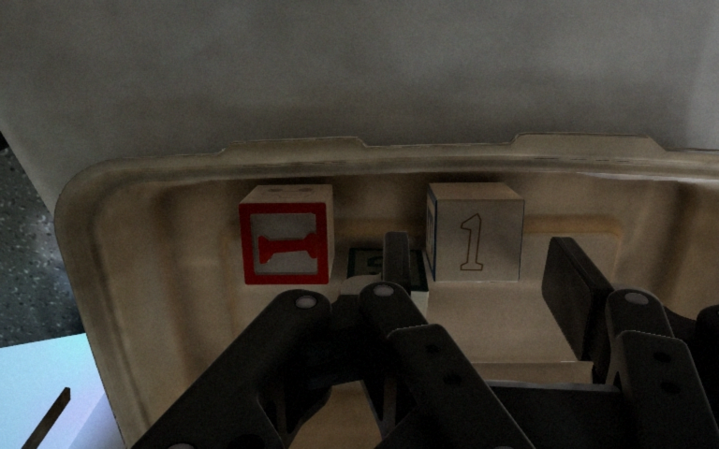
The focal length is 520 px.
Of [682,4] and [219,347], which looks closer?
[682,4]

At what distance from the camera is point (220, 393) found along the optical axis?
9.1 centimetres

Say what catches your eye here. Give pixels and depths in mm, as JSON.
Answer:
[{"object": "wooden block", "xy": [462, 234], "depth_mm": 177}]

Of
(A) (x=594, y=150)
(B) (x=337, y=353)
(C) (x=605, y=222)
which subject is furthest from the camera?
(C) (x=605, y=222)

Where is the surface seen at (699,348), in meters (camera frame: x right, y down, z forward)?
(0.076, 0.028, 0.116)

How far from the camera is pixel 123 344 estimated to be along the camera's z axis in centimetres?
19.6

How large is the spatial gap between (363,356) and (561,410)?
4.7cm

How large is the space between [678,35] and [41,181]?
24.4 centimetres

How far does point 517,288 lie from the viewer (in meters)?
0.220

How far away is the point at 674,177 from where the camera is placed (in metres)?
0.160

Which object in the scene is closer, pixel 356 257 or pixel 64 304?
pixel 356 257

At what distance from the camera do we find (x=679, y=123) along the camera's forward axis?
19.3cm

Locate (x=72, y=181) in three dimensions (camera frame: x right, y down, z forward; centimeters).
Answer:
(-8.6, -1.3, 15.6)

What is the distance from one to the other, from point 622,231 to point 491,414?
15.7 cm

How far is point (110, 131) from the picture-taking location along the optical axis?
7.84 inches

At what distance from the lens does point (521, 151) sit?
0.152 metres

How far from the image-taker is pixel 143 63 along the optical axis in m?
0.187

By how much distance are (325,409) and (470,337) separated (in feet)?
0.255
